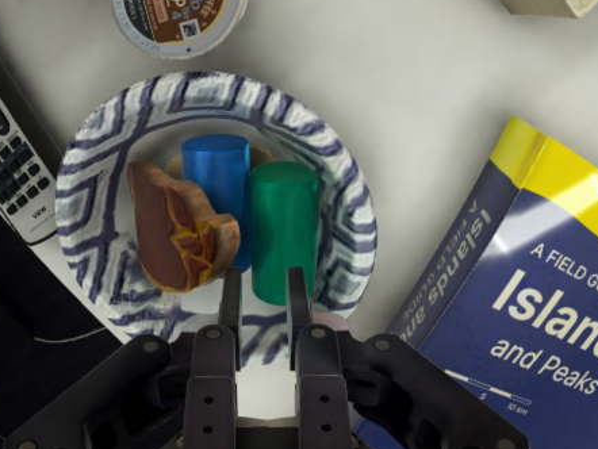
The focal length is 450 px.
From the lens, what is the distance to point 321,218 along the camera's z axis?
21.1 centimetres

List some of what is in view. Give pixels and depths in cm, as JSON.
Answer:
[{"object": "green block", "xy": [271, 185], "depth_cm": 17.7}]

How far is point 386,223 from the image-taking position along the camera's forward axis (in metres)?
0.22

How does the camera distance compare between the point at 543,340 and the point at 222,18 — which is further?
the point at 543,340

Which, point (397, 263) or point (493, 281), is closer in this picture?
point (493, 281)

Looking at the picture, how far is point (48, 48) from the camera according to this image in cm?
19.0

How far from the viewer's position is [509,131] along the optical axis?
19.0cm

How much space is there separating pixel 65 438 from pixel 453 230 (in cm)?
19.0

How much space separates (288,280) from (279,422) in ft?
0.21

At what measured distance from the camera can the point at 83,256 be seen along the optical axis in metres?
0.20

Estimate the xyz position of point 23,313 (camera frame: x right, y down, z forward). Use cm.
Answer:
(-91.2, 29.2, 126.9)

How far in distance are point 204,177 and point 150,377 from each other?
86mm

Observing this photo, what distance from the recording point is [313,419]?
0.10 meters

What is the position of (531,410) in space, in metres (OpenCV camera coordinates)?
(0.131, 0.101, 0.211)

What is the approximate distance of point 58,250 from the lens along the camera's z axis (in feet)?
0.80

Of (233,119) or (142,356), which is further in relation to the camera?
(233,119)

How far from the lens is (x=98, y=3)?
0.18 metres

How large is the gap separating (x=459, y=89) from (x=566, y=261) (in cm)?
9.1
